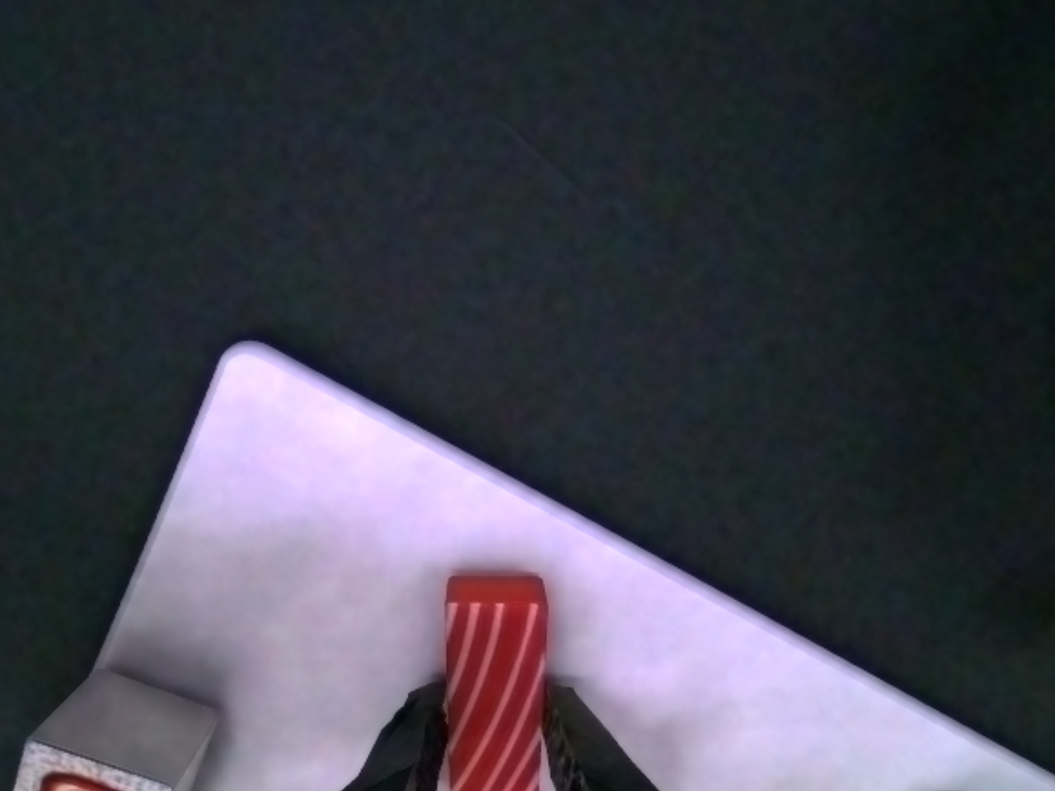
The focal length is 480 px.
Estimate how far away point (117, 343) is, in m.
0.12
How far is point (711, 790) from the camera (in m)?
0.14
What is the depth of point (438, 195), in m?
0.11
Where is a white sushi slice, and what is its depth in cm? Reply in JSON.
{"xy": [128, 733], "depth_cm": 12.3}
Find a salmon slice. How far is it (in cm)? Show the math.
Pixel: (485, 739)
Endpoints: (446, 703), (542, 703)
Span in pixels = 542 − 446 = 96 px
Physical span ≈ 2.4 cm
Distance = focal length × physical span ÷ span in pixels = 480 × 2.4 ÷ 96 = 12.0 cm
